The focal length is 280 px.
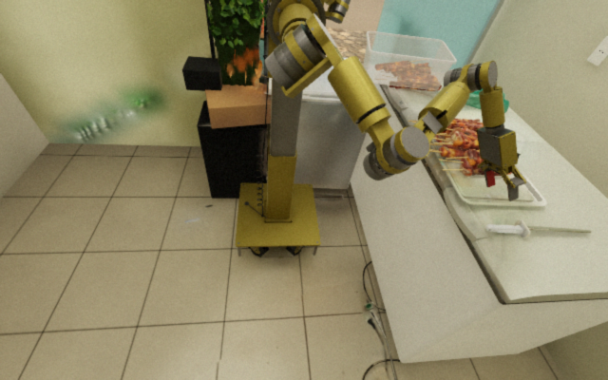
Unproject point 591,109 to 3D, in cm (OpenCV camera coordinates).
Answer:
(147.2, -41.1, 142.5)

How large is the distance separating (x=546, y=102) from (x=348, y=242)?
1.48 meters

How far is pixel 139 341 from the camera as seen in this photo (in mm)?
1454

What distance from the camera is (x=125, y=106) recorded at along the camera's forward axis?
87.55 inches

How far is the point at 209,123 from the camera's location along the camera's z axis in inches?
64.54

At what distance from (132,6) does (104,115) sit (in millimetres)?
937

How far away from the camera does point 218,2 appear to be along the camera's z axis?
1349mm

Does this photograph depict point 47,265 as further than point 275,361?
Yes

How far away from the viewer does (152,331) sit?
149.4 cm

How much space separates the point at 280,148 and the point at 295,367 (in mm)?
1127

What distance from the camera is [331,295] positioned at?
1.73m

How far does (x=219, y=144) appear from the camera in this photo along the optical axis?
5.684ft

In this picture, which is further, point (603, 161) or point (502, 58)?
point (502, 58)

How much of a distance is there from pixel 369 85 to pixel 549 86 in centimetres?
170.5

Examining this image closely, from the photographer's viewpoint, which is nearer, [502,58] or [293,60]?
[293,60]

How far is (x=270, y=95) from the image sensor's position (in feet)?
5.33

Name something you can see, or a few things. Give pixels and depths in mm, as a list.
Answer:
- clear plastic tub [402,50]: 1688 mm
- sharpening steel [522,230]: 912 mm
- tray [539,199]: 1041 mm
- brown cardboard box [240,98]: 1569 mm

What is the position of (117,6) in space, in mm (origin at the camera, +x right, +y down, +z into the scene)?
(-1161, -1143, 1729)
